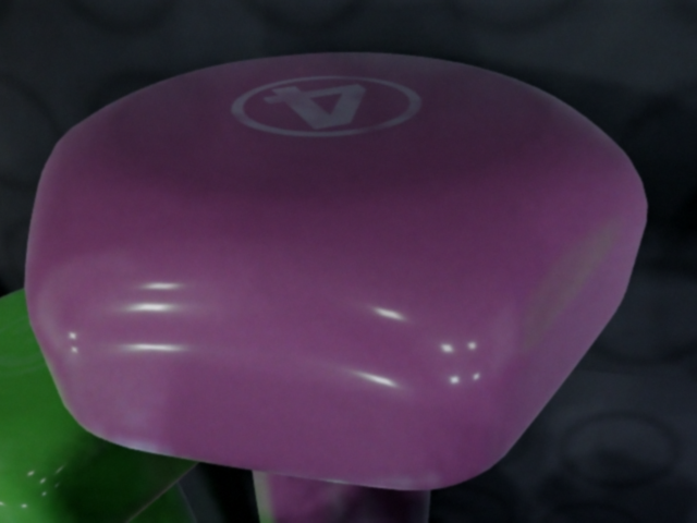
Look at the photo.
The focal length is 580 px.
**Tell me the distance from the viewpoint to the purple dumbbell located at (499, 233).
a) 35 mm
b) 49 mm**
b

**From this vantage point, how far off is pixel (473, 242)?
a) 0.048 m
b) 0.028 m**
a

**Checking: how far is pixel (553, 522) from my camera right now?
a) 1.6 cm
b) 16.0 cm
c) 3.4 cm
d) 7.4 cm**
b

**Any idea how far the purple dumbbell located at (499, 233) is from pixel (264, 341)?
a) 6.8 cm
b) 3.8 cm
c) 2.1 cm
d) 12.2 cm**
c

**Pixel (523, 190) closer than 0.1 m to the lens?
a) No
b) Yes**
b

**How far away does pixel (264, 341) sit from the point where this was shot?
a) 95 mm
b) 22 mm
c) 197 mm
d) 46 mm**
d

